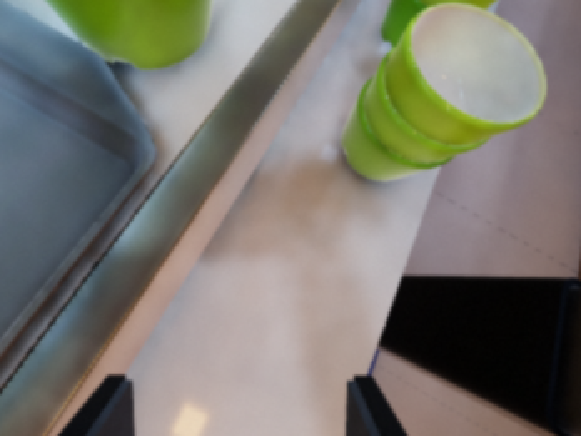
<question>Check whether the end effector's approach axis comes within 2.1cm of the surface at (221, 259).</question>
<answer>No.</answer>
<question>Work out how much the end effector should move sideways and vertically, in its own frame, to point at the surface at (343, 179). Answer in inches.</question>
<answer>Right 3.9in and up 3.2in.</answer>
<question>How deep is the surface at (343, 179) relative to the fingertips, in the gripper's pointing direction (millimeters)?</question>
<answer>Approx. 210mm.</answer>
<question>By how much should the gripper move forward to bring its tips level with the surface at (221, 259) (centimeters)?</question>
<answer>Approx. 16.1cm.</answer>
